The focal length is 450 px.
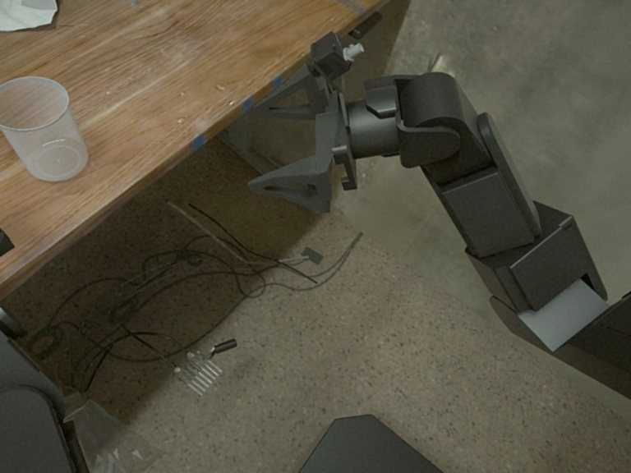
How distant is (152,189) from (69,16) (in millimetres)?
926

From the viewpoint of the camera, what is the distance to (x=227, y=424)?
122.9cm

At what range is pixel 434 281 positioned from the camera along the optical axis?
5.042 feet

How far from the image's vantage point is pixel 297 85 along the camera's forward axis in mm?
465

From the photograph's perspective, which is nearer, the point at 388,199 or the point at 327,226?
the point at 388,199

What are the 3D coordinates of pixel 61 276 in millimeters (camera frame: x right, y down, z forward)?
(-766, 120, 1362)

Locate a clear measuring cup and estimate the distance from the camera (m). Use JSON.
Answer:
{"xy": [43, 115], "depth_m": 0.524}

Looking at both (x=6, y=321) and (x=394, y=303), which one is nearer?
(x=6, y=321)

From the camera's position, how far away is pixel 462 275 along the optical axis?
143.2 centimetres

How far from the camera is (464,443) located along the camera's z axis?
1.302 meters

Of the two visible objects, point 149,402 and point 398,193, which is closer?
point 149,402

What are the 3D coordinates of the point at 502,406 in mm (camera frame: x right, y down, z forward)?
(567, 515, 1373)

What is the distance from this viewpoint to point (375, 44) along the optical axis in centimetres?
107.9

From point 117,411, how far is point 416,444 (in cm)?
82.3

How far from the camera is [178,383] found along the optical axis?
126.2 cm

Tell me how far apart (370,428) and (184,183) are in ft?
3.359

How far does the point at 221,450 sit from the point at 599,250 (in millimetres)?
1074

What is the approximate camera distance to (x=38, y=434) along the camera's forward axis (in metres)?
0.292
